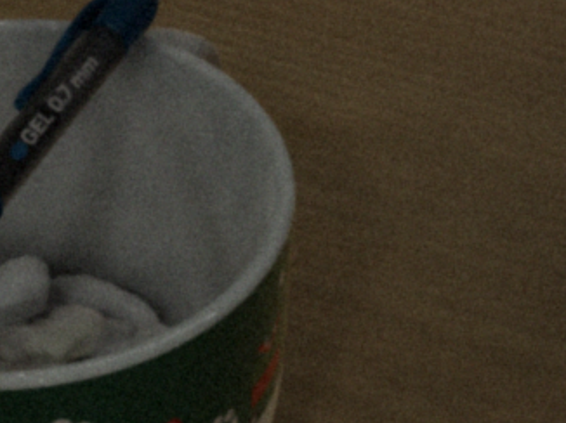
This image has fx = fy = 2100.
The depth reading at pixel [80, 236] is 516 mm.
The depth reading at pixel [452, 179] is 583 mm.
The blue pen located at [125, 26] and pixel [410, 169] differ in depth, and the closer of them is the blue pen located at [125, 26].
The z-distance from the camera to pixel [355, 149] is 592 mm.
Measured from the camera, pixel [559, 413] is 515 mm away.
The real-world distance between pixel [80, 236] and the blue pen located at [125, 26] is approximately 71 mm.
